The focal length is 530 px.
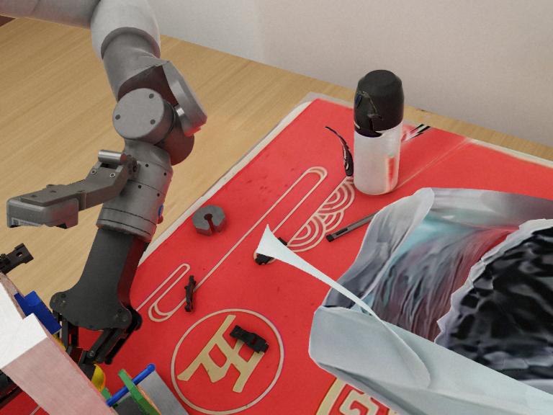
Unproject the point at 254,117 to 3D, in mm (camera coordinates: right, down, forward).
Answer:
(-97, -398, 2339)

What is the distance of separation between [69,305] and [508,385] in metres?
0.39

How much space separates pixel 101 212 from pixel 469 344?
0.36 metres

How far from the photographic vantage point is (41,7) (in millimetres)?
652

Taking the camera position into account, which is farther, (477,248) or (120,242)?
(477,248)

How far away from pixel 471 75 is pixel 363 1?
1.649ft

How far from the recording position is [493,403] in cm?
38.7

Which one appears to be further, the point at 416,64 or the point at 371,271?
the point at 416,64

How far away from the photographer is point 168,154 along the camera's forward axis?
0.55 meters

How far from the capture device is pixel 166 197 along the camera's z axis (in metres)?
2.05

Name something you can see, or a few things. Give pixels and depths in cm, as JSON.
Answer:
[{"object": "large weight", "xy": [211, 215], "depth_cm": 83.0}, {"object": "black notched bar", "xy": [13, 261], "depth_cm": 38.8}, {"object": "black clip", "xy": [189, 302], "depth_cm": 71.7}, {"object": "grey utility knife", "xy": [345, 229], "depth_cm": 78.6}]

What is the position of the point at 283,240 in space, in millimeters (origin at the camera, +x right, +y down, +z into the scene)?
(10, 49, 782)

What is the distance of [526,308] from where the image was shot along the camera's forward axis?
456 mm

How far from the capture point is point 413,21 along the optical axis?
1.99m

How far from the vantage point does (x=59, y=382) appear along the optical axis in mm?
319

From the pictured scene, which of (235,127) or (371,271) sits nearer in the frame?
(371,271)

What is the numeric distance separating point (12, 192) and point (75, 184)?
195.0cm

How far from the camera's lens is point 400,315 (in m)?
0.58
